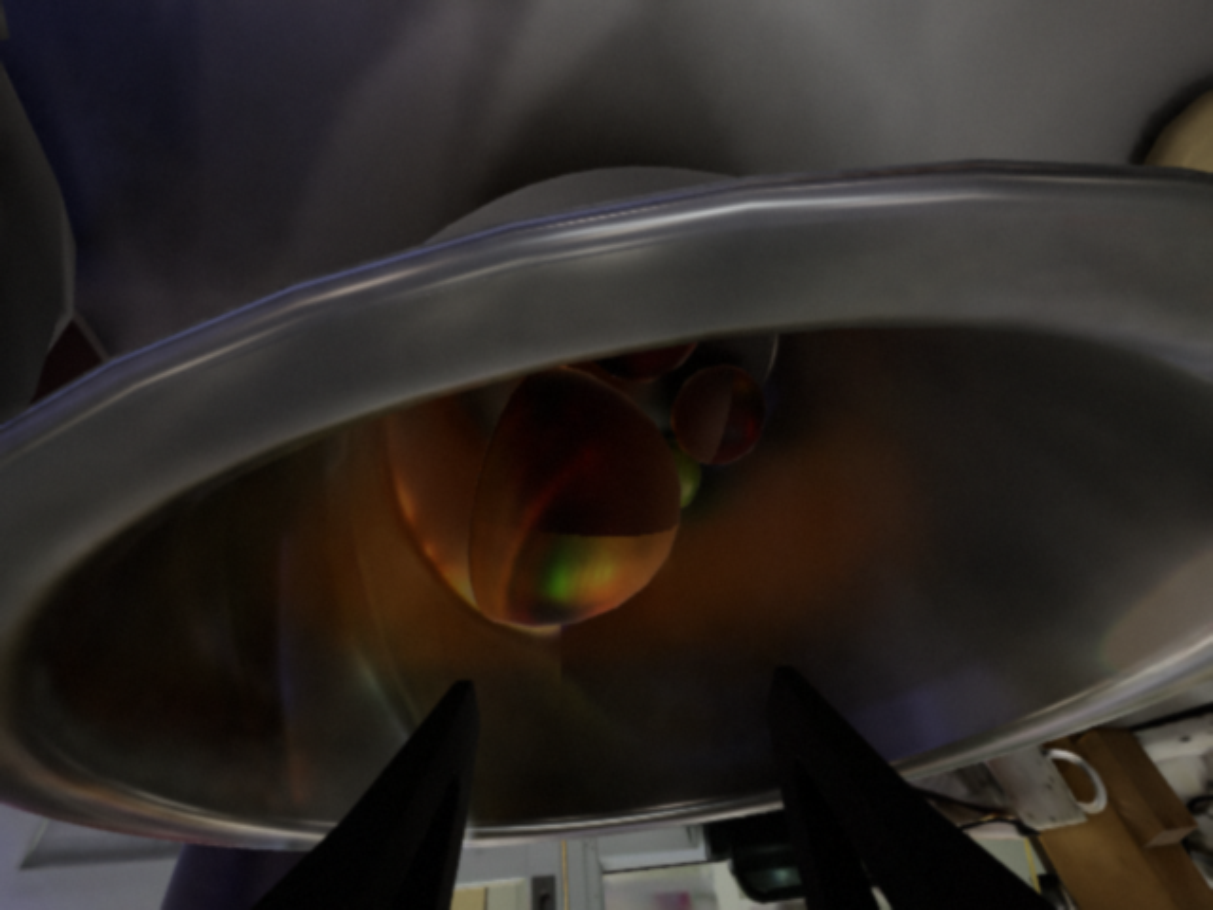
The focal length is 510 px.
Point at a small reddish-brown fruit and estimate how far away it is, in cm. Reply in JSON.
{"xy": [728, 399], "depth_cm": 13.9}
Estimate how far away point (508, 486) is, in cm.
11.2
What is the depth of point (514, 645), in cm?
15.9
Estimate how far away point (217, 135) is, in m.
0.103
